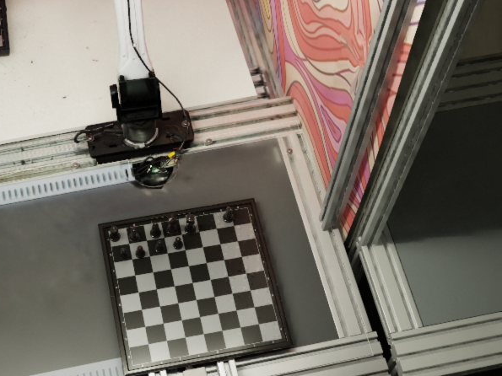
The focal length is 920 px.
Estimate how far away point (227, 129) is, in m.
1.770
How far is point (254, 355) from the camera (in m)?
1.563
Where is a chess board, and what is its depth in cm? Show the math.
Position in the image: (221, 309)
Edges: (111, 300), (274, 271)
Size in pixels = √((274 − 111)² + (300 − 271)²) = 166 px
Physical size ≈ 28.8 cm
Distance = focal length × physical size ÷ size in pixels = 920 × 28.8 ÷ 166 = 159.6 cm
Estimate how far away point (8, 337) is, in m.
1.575
